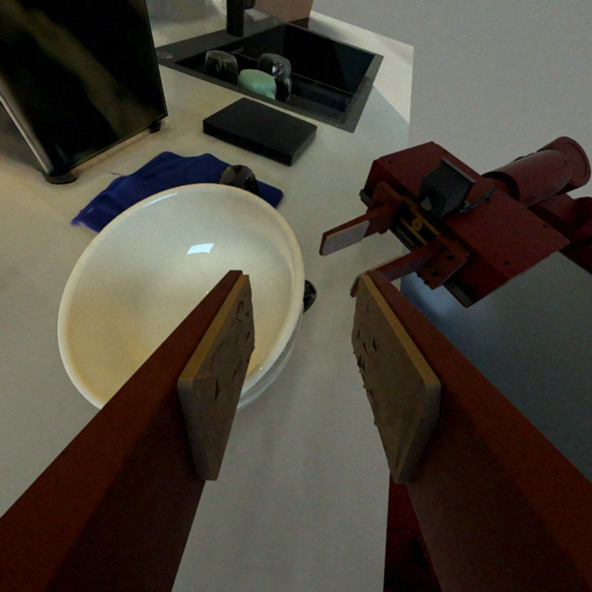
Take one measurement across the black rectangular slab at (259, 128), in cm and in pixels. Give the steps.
Physical span: about 14.3 cm
Opposite edges: (216, 111), (305, 147)
Apparent span = sqrt((305 - 216)^2 + (147 - 111)^2) = 96 px
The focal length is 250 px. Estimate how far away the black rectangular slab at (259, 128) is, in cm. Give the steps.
Depth = focal length * physical span / apparent span = 250 * 14.3 / 96 = 37.2 cm
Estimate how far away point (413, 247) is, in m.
0.21
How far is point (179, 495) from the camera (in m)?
0.03
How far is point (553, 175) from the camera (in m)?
0.23
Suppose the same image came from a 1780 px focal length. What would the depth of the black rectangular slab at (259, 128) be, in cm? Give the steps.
Depth = focal length * physical span / apparent span = 1780 * 14.3 / 96 = 265.1 cm
